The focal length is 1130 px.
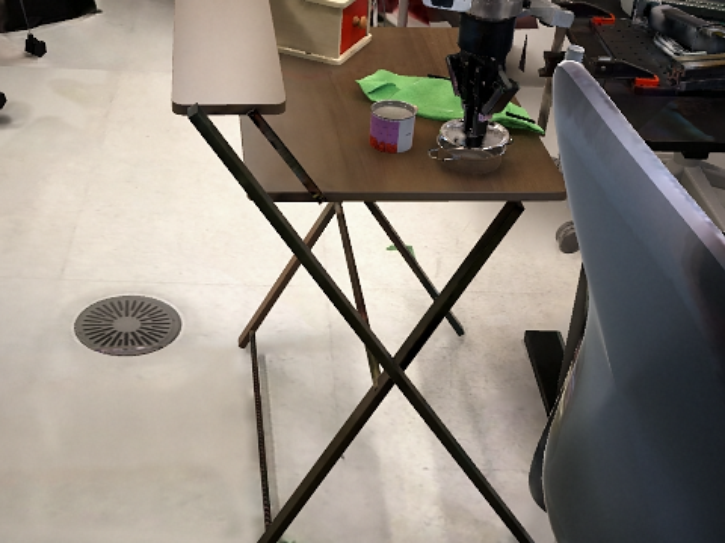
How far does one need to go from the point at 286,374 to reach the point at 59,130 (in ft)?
4.24

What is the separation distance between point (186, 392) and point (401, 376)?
0.72 meters

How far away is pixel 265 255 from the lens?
107.16 inches

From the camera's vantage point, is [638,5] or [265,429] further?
[265,429]

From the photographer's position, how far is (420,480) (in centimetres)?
209.2

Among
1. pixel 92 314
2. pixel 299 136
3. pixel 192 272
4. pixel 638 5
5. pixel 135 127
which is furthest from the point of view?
pixel 135 127

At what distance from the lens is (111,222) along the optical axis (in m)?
2.80

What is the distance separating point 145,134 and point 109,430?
1305mm

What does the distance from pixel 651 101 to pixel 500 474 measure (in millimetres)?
783

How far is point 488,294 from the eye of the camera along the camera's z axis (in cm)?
265.1

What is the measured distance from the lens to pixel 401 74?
1.89m

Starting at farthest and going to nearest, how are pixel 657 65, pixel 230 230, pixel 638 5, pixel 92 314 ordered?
pixel 230 230, pixel 92 314, pixel 638 5, pixel 657 65

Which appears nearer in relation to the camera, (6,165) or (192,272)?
(192,272)

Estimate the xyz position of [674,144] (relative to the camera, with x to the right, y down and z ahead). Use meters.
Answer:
(0.432, -0.177, 1.585)

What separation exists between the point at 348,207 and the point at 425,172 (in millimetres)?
1373

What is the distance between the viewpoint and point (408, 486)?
2.08 metres

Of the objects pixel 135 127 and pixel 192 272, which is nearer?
pixel 192 272

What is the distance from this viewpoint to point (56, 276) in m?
2.57

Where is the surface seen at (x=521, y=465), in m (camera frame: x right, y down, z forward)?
(0.301, 0.367, 2.151)

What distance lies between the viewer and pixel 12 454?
2060mm

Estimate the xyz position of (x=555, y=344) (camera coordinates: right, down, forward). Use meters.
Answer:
(0.415, 0.158, 2.455)

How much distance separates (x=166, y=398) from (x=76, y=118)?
1.35 m

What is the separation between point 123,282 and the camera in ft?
8.44
